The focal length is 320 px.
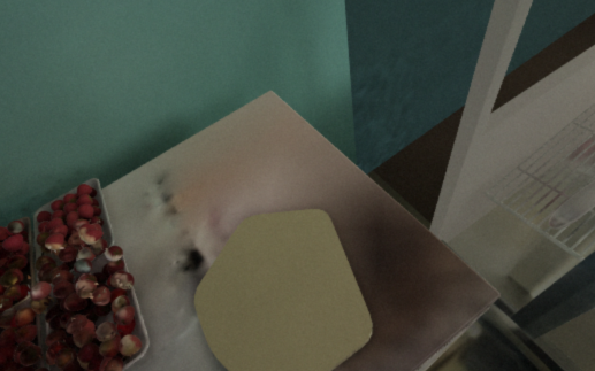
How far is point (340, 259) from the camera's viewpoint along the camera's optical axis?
50.5 cm

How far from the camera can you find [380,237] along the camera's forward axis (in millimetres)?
535

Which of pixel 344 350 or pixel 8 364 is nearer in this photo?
pixel 344 350

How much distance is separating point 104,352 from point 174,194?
1.009ft

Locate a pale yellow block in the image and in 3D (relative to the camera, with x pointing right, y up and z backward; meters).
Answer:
(303, 277), at (0.009, -0.141, -0.499)

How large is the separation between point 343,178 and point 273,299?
255 mm

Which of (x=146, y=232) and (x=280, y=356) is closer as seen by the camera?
(x=280, y=356)

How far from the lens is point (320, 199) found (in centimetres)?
59.9

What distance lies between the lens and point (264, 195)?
0.628 m

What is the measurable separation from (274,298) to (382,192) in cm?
26.1

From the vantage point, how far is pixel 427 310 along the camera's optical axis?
0.461m

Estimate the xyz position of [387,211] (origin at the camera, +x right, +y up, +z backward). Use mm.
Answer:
(153, -46, -559)

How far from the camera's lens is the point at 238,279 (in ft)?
1.693

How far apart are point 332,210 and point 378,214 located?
3.12 inches

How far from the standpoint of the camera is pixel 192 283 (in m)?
0.551

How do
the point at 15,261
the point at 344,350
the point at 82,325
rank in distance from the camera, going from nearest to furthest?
the point at 344,350
the point at 82,325
the point at 15,261

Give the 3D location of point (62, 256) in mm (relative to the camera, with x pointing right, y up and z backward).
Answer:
(-415, -127, -565)

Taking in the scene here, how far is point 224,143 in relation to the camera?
2.411 ft
